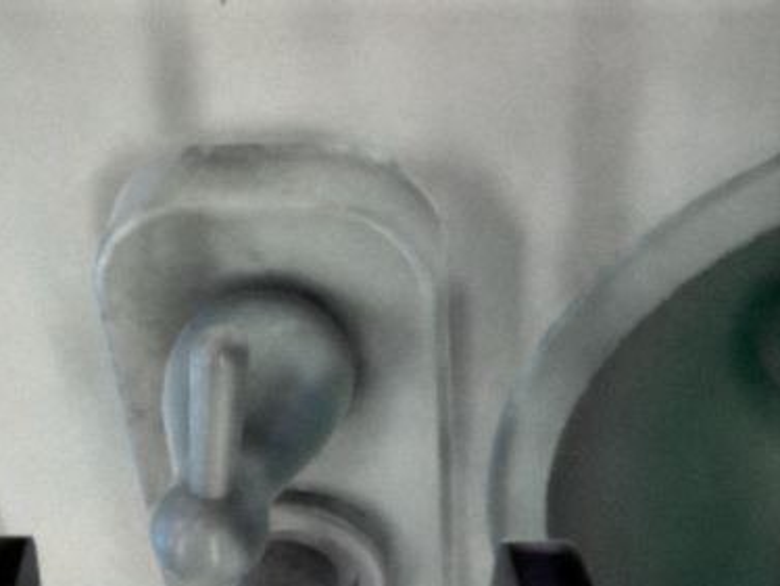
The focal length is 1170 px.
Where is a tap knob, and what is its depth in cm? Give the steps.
Pixel: (255, 388)
Edge pixels: (165, 394), (298, 473)
Size in the image = sqrt((298 - 165)^2 + (473 - 394)^2) = 155 px
Real size: about 2.4 cm
Depth = focal length * real size / size in the image = 1170 * 2.4 / 155 = 18.1 cm
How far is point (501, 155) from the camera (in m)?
0.185
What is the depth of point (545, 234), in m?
0.193
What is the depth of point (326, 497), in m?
0.212
